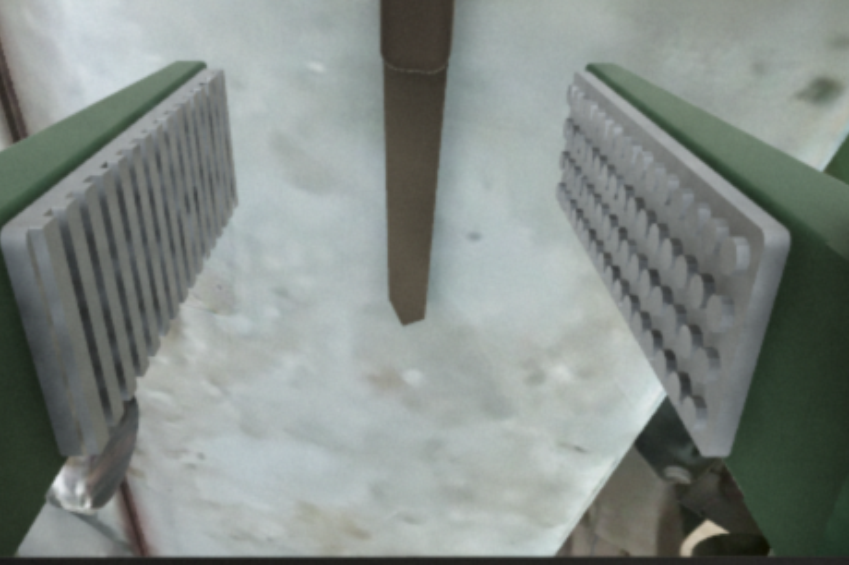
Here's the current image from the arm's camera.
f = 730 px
1. tool tip to the brown knife at <416, 113>, distance please
I'd put it at 36 mm.
2. I'm trying to aim at the spot at pixel <429, 6> — tell me the sideways and up/down shift.
Needs 6 mm right and 17 mm up to point at the spot at pixel <429, 6>.
3. How should I move — left/right, up/down — so the gripper aims at the spot at pixel <394, 19>?
0 mm left and 15 mm up.
4. Camera-to-spot at pixel <429, 6> range?
Maybe 130 mm.
